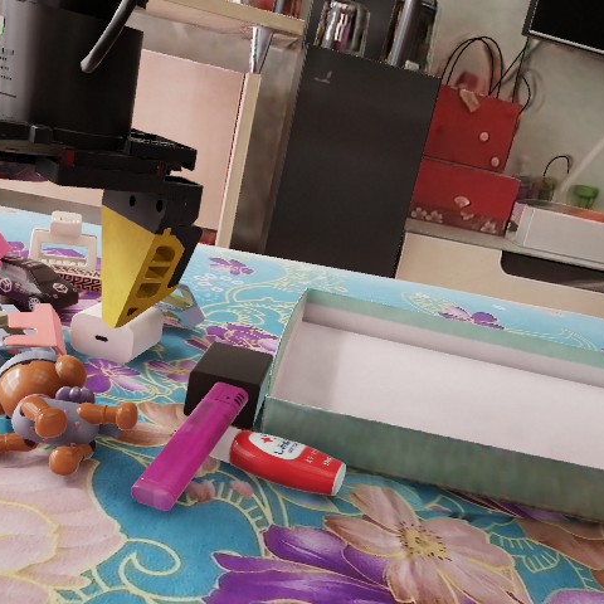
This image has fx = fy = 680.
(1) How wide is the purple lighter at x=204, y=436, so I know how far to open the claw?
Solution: 0.8 inches
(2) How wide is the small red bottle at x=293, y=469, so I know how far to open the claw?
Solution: 0.9 inches
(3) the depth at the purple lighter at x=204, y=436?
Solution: 12.7 inches
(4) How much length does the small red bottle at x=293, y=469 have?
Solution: 2.3 inches
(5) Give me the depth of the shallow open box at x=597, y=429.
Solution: 19.5 inches
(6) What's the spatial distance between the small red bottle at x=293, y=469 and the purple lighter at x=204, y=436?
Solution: 1.8 inches
